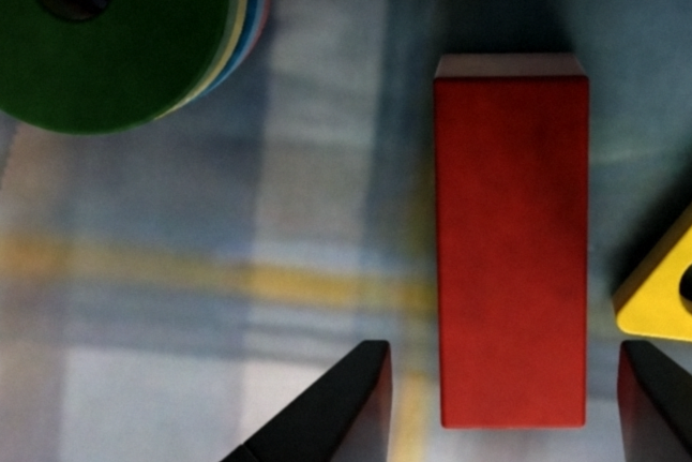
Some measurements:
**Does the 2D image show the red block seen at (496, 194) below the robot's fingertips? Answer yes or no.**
No.

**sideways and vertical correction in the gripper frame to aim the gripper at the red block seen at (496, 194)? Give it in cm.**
Move the gripper 0.1 centimeters left and 1.9 centimeters up.

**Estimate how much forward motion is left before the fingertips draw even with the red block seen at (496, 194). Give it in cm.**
That'd be 1.6 centimeters.

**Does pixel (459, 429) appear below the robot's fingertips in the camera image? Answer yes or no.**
Yes.

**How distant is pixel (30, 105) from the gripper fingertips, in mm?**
Approximately 78 millimeters.

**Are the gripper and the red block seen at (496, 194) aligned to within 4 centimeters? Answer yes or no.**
Yes

